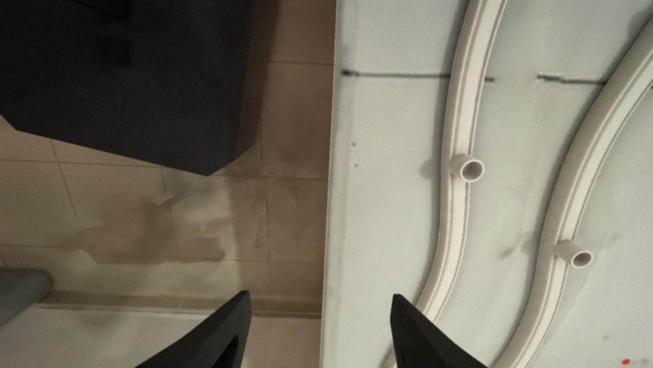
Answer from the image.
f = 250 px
Prompt: Range to the spot at (64,33)? (Unit: centimetres)
Response: 43.2 cm

Prompt: Range to the spot at (76,4)? (Unit: centimetres)
Response: 54.5 cm

Prompt: Range to the spot at (161,10)? (Unit: centimetres)
Response: 54.9 cm

Prompt: Range to the spot at (50,52)? (Unit: centimetres)
Response: 41.8 cm

Prompt: Range to the spot at (317,313)? (Unit: centimetres)
Response: 108.5 cm

Prompt: Range to the spot at (541,278)? (Unit: centimetres)
Response: 19.7 cm

